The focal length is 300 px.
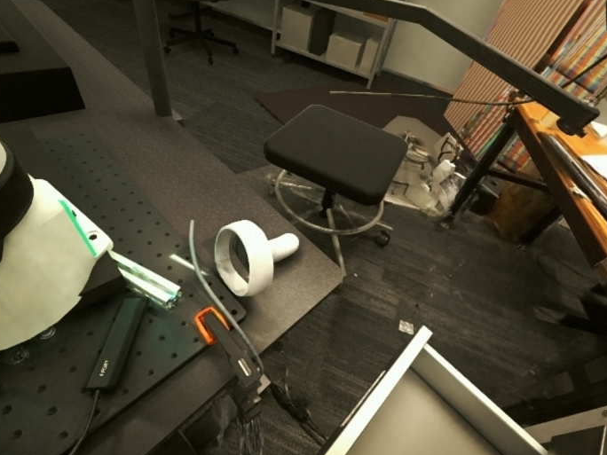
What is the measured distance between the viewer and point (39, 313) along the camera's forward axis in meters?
0.278

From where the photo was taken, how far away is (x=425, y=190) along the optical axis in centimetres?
188.8

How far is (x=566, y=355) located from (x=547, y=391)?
0.773m

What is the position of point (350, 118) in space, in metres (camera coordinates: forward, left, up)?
(1.281, -0.200, 0.461)

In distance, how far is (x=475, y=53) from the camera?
436 mm

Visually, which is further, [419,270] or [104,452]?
[419,270]

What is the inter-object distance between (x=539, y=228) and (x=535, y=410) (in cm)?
109.6

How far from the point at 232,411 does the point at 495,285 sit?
1338mm

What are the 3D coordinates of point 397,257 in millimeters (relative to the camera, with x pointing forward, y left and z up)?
(1502, -472, -152)

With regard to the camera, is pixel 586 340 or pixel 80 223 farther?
pixel 586 340

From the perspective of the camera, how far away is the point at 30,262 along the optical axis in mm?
258

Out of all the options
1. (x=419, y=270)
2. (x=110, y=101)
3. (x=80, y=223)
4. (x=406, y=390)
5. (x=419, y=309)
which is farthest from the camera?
(x=419, y=270)

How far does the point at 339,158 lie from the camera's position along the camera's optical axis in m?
1.064

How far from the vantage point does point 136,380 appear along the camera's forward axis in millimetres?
306

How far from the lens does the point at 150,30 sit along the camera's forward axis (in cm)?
52.5

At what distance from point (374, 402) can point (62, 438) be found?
0.303 m

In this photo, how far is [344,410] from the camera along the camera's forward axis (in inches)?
39.66

